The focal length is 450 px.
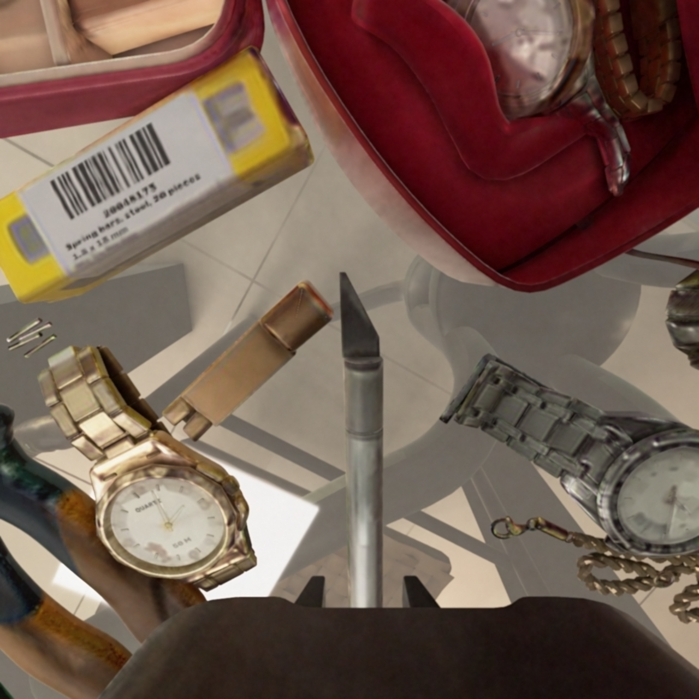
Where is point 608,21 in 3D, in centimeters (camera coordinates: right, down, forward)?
(5.9, -7.4, 10.2)

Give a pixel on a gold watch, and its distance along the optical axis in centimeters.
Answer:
(160, 529), 14.7 centimeters

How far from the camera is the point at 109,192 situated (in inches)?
4.45

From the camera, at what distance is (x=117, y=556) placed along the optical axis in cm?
14.6

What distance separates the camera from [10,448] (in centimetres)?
14.6

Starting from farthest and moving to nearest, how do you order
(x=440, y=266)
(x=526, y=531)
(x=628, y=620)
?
1. (x=526, y=531)
2. (x=440, y=266)
3. (x=628, y=620)

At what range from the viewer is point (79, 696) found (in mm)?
162

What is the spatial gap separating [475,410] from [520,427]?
0.056ft

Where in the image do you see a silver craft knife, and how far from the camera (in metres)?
[364, 350], 0.142 metres

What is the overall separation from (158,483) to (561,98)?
0.152 metres

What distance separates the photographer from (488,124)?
10.4cm

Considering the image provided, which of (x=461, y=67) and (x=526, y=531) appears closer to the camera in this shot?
(x=461, y=67)

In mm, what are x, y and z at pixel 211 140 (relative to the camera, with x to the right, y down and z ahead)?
(-34, -51, 110)

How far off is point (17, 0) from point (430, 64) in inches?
4.40

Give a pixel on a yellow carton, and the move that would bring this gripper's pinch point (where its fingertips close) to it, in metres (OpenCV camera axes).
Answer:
[127, 220], offset (-0.061, -0.106, -0.024)

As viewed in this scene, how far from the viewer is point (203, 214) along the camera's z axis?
0.125 meters

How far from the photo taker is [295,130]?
109 mm

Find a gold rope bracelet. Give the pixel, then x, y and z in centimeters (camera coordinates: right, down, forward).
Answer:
(612, 560), at (9.6, 7.7, 16.5)

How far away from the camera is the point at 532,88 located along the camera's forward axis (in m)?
0.103

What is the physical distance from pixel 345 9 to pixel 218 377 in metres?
0.107

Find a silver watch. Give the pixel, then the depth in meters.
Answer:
(653, 486), 0.138 meters

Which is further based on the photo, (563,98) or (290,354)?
(290,354)
